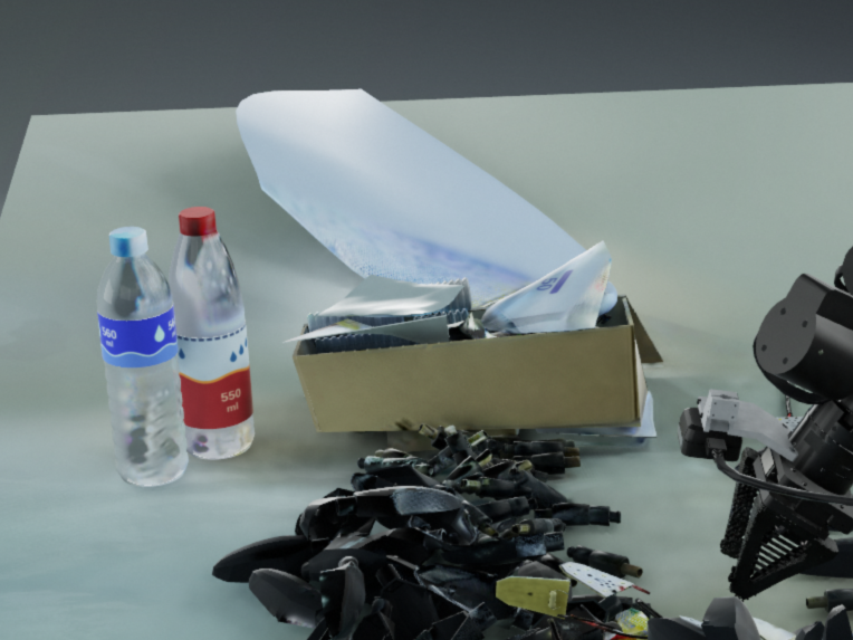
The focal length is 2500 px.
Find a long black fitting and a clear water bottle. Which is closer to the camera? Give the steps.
Long black fitting: at (523, 548), depth ≈ 191.5 cm
Clear water bottle: at (150, 446), depth ≈ 212.7 cm
Comparison: 191.5 < 212.7
Closer to the camera: long black fitting
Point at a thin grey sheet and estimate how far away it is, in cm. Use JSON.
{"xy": [402, 294], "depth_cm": 224.4}
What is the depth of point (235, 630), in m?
1.919
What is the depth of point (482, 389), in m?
2.162
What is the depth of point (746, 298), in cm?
250.2
